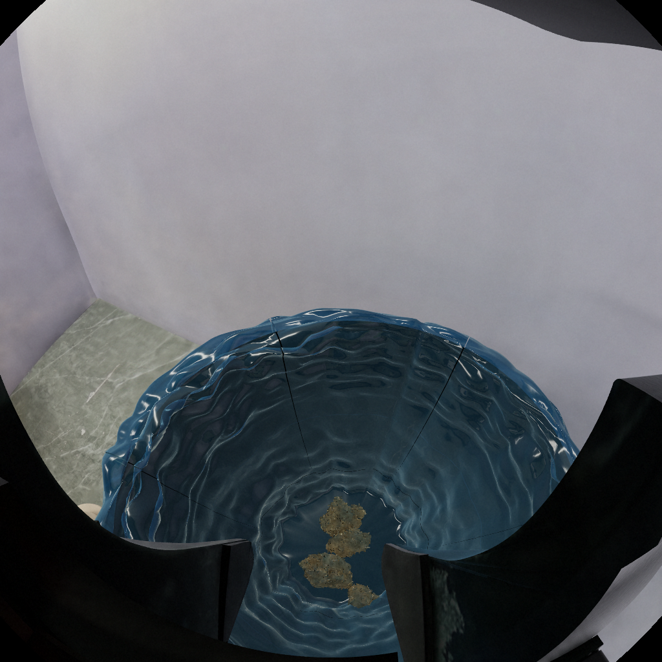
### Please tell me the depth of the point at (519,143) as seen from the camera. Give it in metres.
0.142

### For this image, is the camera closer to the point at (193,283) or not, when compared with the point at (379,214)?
No

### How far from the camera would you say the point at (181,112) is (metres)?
0.213

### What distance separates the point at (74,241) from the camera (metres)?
0.545

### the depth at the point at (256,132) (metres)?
0.211

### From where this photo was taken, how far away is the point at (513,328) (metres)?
0.240

